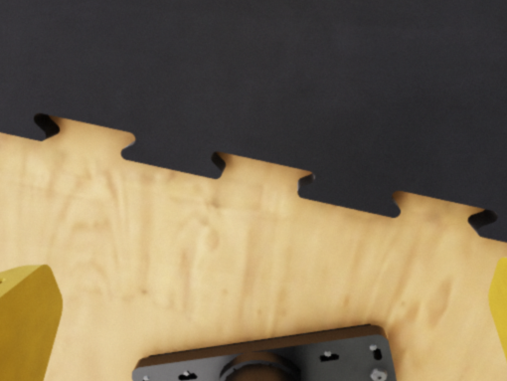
How far across, left or right, is the surface at (329, 168) from the jaws? I need it in cm. Answer: right: 4
How far across, left or right, is the surface at (57, 208) from the jaws? I need it in cm. Answer: left: 16
Would a 10 cm advance of the TCP along its approach vector fall short of the surface at (329, 168)? Answer yes or no. Answer: yes
Would the hand remain short of the surface at (57, 208) following a 7 cm forward move along its axis? Answer yes or no. Answer: yes
